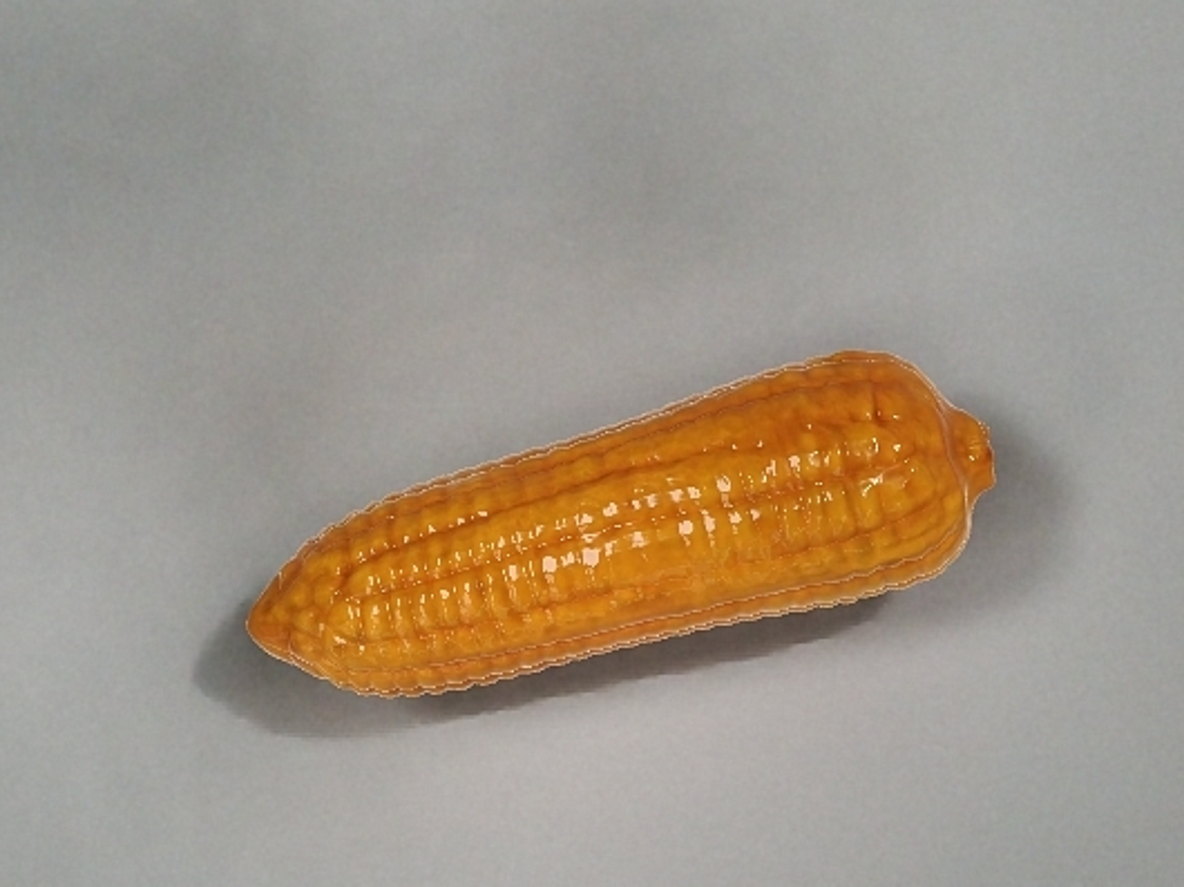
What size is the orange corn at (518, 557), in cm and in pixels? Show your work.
Real span ≈ 13.6 cm
Edge pixels: (246, 626), (989, 440)
Span in the image = sqrt((989 - 246)^2 + (626 - 440)^2) = 766 px
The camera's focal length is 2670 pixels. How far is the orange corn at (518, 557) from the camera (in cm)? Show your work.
Depth = focal length * real span / span in the image = 2670 * 13.6 / 766 = 47.4 cm
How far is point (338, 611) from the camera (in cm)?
47.2
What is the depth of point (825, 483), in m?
0.452
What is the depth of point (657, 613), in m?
0.461
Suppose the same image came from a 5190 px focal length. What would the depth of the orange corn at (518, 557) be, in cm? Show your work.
Depth = focal length * real span / span in the image = 5190 * 13.6 / 766 = 92.1 cm
